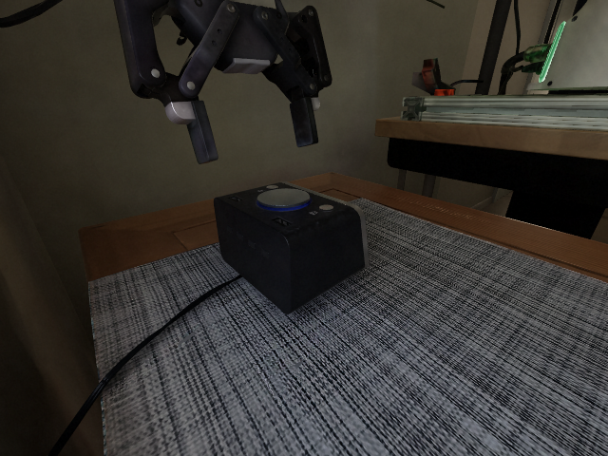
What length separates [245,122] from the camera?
692 millimetres

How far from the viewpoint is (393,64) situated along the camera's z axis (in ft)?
3.142

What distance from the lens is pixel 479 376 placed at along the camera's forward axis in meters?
0.148

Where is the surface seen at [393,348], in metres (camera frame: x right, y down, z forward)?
(0.054, 0.072, 0.165)

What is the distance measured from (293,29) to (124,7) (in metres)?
0.121

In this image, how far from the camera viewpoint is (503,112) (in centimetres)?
40.0

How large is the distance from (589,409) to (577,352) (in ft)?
0.130

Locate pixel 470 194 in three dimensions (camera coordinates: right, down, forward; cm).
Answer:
(110.8, -22.4, 182.6)

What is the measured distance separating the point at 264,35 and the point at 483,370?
0.831ft

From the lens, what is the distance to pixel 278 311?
194 millimetres

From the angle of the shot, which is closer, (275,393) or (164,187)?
(275,393)

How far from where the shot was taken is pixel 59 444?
0.131 metres

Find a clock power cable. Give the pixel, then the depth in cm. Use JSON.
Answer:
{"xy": [61, 440], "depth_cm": 13.1}

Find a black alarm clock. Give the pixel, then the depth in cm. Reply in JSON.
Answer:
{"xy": [296, 244], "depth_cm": 15.8}

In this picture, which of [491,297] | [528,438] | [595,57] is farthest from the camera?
[595,57]

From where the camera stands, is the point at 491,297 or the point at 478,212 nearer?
the point at 491,297

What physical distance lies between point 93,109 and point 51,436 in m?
0.501

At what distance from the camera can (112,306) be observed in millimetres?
198

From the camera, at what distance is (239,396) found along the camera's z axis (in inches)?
5.42
